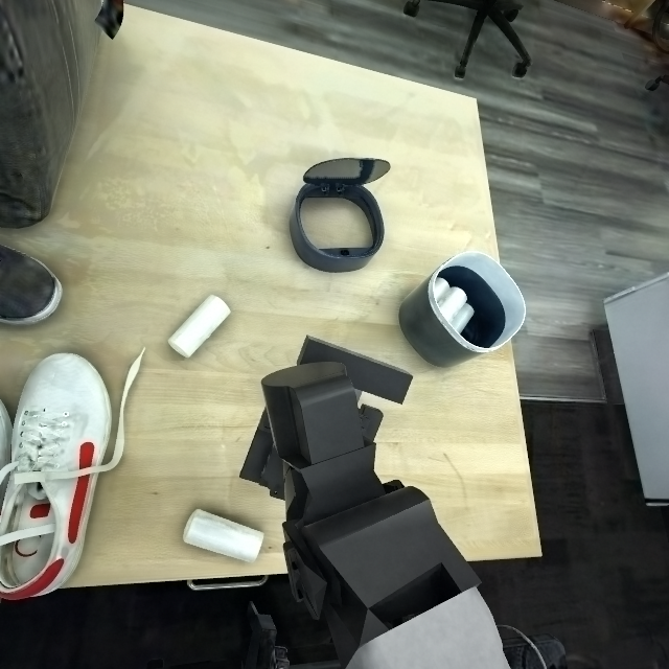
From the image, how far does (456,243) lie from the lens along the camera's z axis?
2.427ft

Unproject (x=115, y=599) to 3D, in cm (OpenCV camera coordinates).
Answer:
(-57.1, 69.1, 115.5)

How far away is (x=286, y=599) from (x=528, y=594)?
825mm

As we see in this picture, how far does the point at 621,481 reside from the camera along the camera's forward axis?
174.0cm

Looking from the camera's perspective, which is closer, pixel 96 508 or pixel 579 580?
pixel 96 508

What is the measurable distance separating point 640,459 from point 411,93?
160.6cm

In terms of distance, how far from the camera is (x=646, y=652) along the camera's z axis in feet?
5.078

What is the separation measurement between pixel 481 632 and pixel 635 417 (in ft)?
6.120

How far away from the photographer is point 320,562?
22.4cm

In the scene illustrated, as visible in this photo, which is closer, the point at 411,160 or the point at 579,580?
the point at 411,160

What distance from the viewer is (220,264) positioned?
604mm

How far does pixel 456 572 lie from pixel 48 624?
1.320m

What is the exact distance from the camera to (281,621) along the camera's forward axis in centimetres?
125.0

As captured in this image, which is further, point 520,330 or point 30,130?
point 520,330

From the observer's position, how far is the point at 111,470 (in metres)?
0.492

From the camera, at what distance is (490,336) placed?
2.159ft

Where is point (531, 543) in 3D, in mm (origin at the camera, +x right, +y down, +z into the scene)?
(273, 289, 613)
